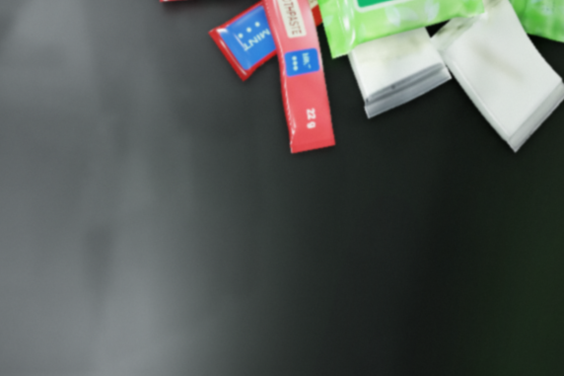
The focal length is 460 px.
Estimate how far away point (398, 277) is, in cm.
38.9
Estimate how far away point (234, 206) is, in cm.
36.6
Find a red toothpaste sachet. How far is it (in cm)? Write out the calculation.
Location: (305, 77)
Edges: (280, 67), (321, 59)
Size in pixels = √((321 - 280)² + (67 - 59)²) = 42 px
Real size ≈ 3.5 cm
Distance = focal length · real size / size in pixels = 460 · 3.5 / 42 = 38.3 cm
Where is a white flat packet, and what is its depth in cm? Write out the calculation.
Location: (387, 63)
Edges: (357, 84), (437, 50)
Size in pixels = √((437 - 357)² + (84 - 50)²) = 87 px
Real size ≈ 7.6 cm
Distance = focal length · real size / size in pixels = 460 · 7.6 / 87 = 40.2 cm
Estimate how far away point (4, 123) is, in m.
0.338
